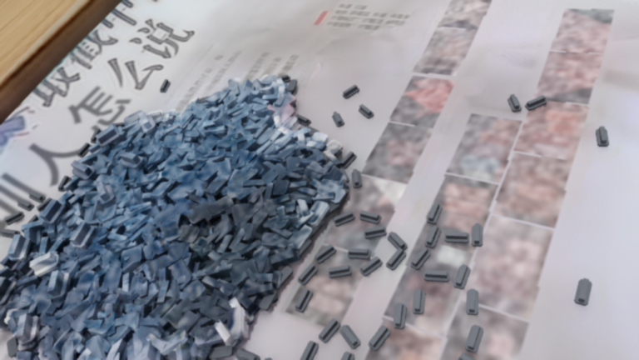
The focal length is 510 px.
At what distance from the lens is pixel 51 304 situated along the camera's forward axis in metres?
0.140

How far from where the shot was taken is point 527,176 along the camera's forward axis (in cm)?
13.3

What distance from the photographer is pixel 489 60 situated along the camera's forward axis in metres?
0.164

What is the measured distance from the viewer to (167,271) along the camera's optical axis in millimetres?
139

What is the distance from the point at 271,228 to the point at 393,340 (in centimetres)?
4.4

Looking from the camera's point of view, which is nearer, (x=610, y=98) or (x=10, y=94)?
(x=610, y=98)

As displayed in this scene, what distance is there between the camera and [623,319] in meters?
0.105

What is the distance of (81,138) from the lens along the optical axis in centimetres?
18.7

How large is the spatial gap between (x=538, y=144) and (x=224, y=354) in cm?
9.8

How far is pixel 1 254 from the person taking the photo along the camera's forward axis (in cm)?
16.2

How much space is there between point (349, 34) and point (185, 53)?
2.69 inches

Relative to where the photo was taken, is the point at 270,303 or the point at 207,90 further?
the point at 207,90

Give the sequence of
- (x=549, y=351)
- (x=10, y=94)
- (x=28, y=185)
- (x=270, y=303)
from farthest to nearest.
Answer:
(x=10, y=94) → (x=28, y=185) → (x=270, y=303) → (x=549, y=351)

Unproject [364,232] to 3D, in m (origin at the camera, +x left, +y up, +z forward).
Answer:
(-0.012, -0.013, 0.132)

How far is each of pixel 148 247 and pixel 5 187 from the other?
69 millimetres

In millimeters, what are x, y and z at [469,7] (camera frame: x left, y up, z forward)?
(-54, 62, 184)

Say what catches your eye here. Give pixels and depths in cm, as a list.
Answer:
- small dark rectangular block (79, 242): 15.0 cm

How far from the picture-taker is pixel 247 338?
0.124 meters
